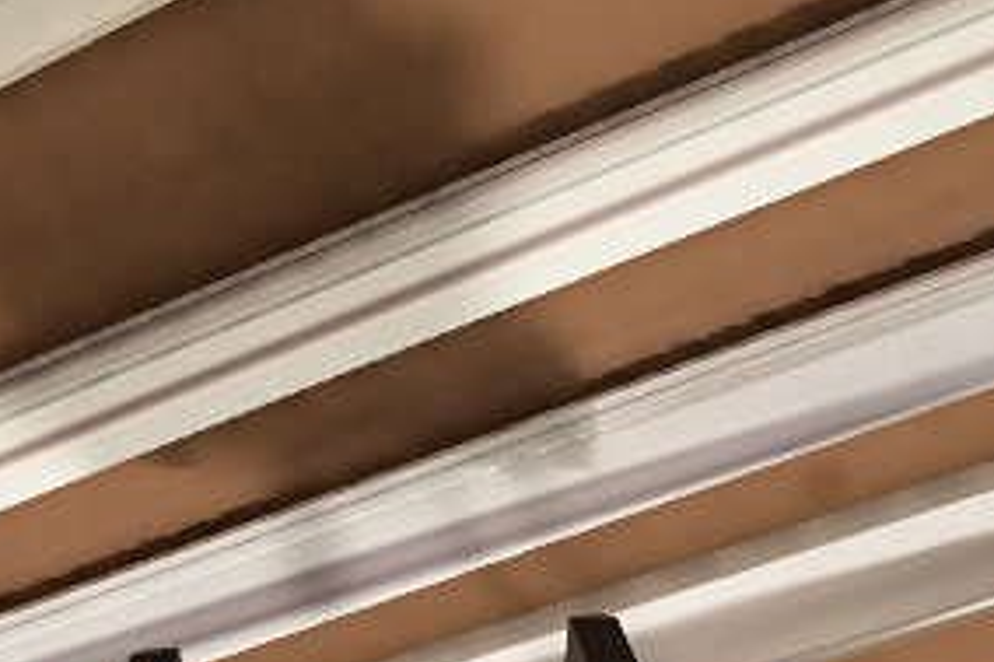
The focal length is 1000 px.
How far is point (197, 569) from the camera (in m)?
0.239
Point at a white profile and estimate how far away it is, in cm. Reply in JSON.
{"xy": [719, 404], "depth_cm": 22.6}
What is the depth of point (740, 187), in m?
0.203
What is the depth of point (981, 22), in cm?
18.5
